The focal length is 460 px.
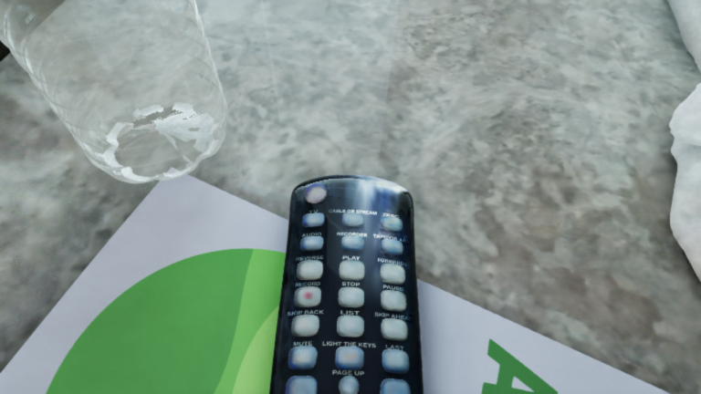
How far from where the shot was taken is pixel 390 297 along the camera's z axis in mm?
155

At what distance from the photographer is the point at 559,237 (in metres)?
0.199

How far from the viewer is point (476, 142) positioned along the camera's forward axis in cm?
22.4

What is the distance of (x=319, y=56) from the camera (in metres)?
0.251

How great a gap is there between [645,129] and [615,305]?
3.91 inches

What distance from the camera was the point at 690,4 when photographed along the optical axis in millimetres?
255

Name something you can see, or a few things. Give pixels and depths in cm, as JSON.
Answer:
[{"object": "black remote control", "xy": [366, 262], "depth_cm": 16.2}]

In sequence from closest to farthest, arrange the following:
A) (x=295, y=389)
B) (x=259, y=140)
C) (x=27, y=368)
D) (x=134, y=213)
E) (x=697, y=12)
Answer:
(x=295, y=389) → (x=27, y=368) → (x=134, y=213) → (x=259, y=140) → (x=697, y=12)

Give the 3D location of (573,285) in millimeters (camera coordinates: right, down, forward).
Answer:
(91, 36, 188)

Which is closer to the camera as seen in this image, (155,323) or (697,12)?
(155,323)

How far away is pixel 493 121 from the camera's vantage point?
0.231m

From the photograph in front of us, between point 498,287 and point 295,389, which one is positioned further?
point 498,287

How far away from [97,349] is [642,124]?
26.2 cm

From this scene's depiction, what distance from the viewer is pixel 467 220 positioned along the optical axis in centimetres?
20.2

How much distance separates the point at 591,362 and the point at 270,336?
117 mm

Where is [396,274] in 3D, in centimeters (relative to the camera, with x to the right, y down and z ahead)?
(1.6, 2.7, 16.0)

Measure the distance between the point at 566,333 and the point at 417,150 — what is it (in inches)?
3.94

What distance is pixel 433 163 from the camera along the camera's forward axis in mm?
217
